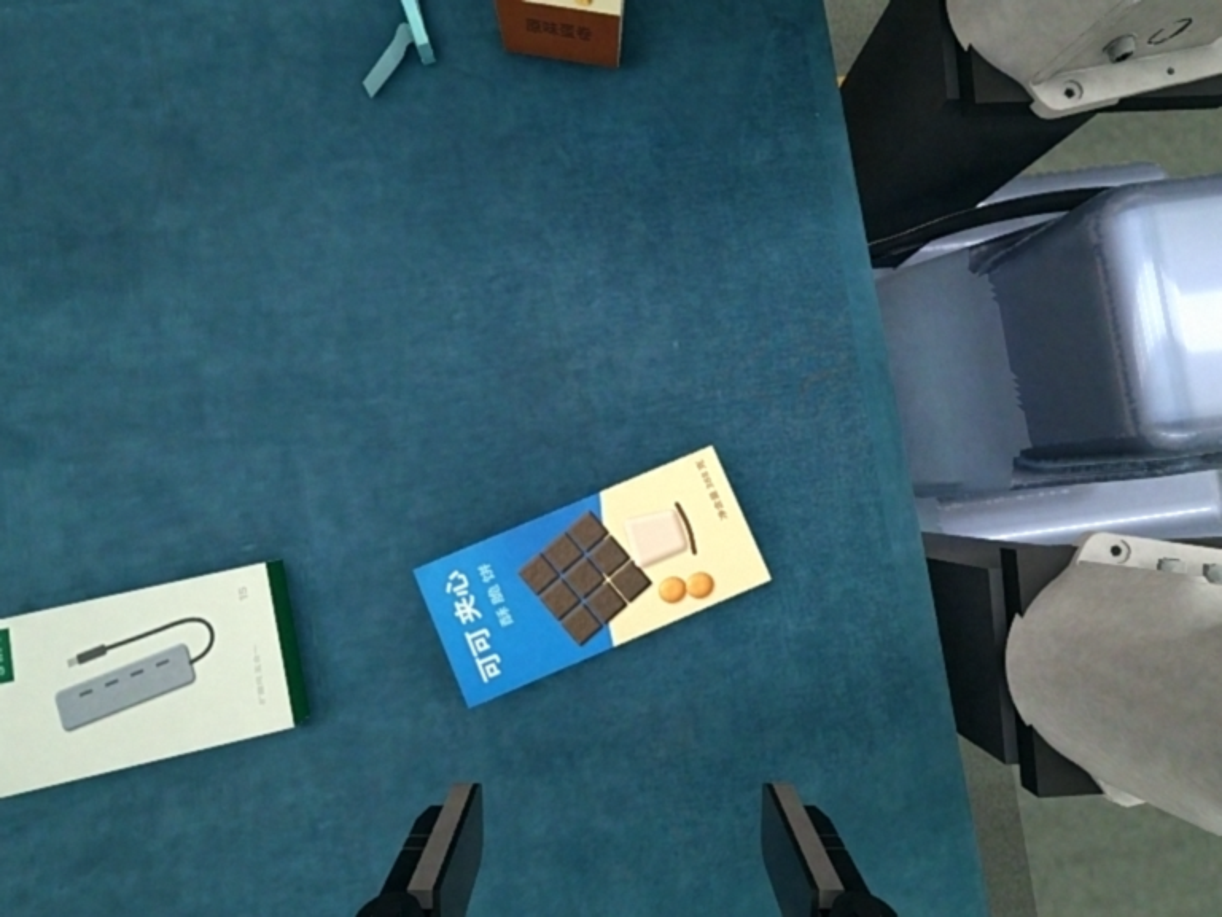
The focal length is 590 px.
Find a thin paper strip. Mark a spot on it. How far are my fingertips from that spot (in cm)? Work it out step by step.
Where the fingertips would meet: pixel (622, 810), depth ~ 15.6 cm
Thin paper strip: pixel (389, 54), depth ~ 43.1 cm
Forward = object depth - fingertip depth = 43.1 - 15.6 = 27.5 cm
Right of the fingertips ~ -16.6 cm
Down from the fingertips ~ -38.9 cm
Distance = sqrt(forward**2 + right**2 + down**2) = sqrt(27.5**2 + (-16.6)**2 + (-38.9)**2) = 50.4 cm
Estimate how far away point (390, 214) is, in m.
0.438
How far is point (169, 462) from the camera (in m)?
0.423
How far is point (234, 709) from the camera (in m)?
0.391
